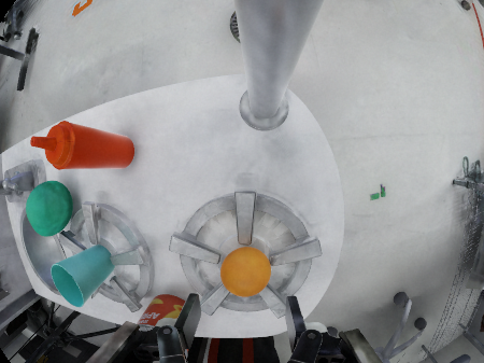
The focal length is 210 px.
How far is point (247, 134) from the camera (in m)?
0.18
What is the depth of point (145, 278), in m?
0.19
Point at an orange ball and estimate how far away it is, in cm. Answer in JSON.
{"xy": [238, 267], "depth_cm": 14.9}
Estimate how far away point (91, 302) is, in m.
0.21
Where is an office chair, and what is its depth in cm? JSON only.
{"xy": [400, 297], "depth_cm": 66.7}
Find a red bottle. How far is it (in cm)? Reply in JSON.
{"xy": [84, 152], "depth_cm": 11.2}
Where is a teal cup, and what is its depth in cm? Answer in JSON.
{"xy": [77, 267], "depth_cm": 13.3}
